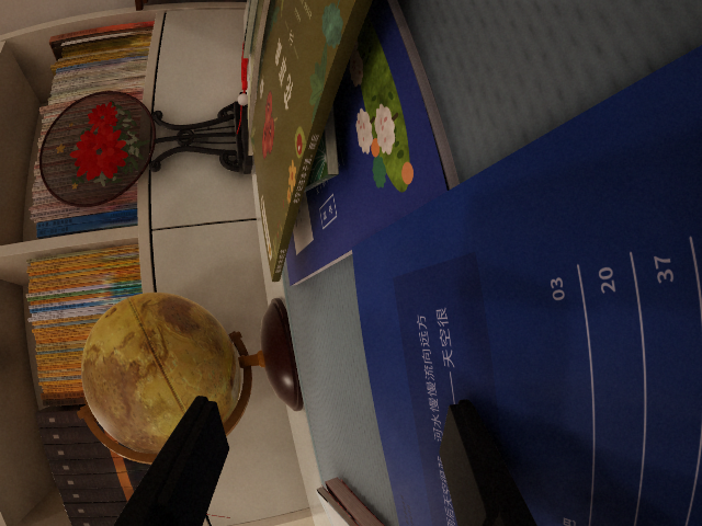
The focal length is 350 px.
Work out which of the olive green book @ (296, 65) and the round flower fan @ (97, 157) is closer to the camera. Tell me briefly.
The olive green book.

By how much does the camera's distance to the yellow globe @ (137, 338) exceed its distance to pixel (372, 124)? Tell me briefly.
Something like 162 mm.

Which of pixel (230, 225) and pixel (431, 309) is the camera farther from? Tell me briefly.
Pixel (230, 225).

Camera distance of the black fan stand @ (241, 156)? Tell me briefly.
Approximately 542 mm.

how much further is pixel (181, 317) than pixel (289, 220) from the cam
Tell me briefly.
147 mm.

